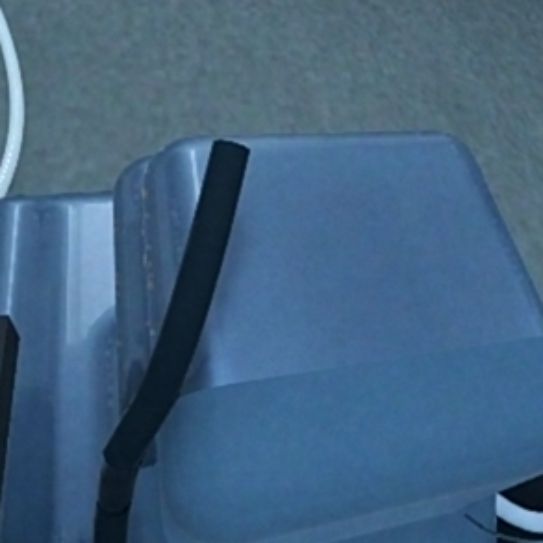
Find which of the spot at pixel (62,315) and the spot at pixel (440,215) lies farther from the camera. The spot at pixel (62,315).
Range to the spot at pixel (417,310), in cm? 27.7 cm.
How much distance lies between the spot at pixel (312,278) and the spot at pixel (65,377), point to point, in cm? 43.2 cm.
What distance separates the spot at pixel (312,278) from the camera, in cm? 27.7 cm.
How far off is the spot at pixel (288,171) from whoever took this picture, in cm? 30.7 cm.
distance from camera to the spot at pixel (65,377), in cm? 63.1 cm.
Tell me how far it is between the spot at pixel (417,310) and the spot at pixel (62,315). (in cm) 48.5 cm.
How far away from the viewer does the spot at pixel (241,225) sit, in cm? 28.7 cm.
